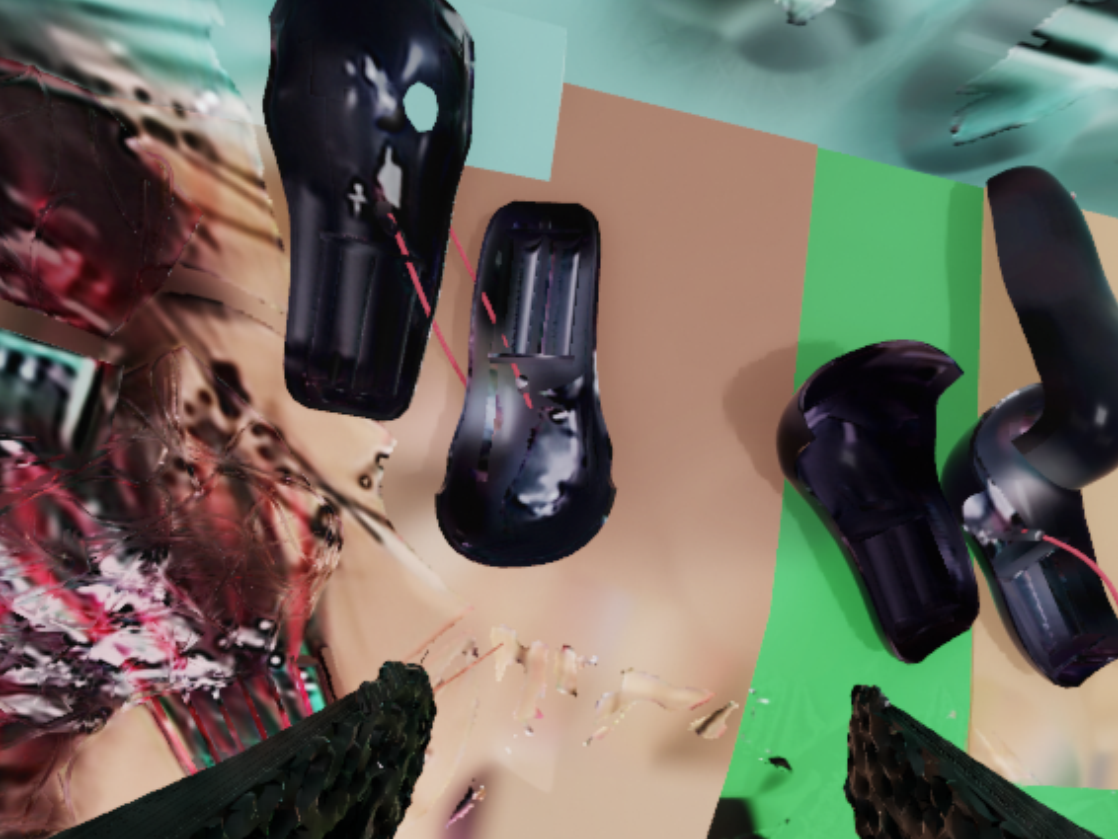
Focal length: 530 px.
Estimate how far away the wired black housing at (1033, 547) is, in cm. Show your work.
Real size ≈ 13.6 cm
Endpoints: (983, 414), (1084, 682)
Size in pixels = √((1084 − 983)² + (682 − 414)²) = 286 px
Distance from the camera = focal length × real size ÷ size in pixels = 530 × 13.6 ÷ 286 = 25.2 cm
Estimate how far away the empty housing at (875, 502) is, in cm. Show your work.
Real size ≈ 13.1 cm
Endpoints: (864, 347), (886, 651)
Size in pixels = √((886 − 864)² + (651 − 347)²) = 305 px
Distance from the camera = focal length × real size ÷ size in pixels = 530 × 13.1 ÷ 305 = 22.8 cm
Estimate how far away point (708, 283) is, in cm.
24.1
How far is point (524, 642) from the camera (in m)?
0.227
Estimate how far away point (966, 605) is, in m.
0.245
